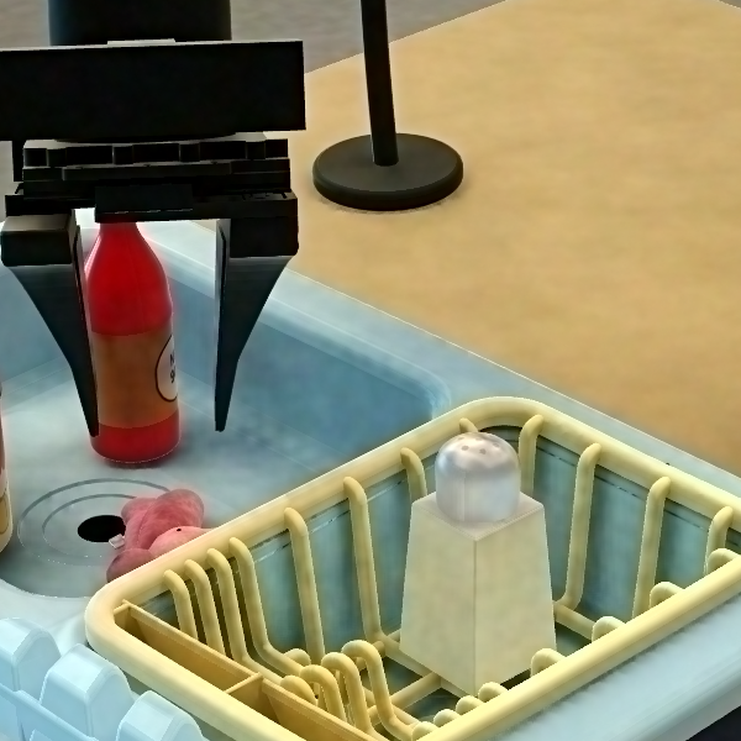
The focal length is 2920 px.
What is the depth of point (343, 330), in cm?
101.9
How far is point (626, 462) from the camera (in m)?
0.923
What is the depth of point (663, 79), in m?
1.487
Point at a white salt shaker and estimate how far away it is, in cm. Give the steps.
Location: (458, 621)
Endpoints: (405, 570), (548, 557)
Span in the image = √((548 − 405)² + (570 − 557)²) = 144 px
Real span ≈ 4.5 cm
Distance = focal length × real span ÷ span in the image = 2920 × 4.5 ÷ 144 = 91.2 cm
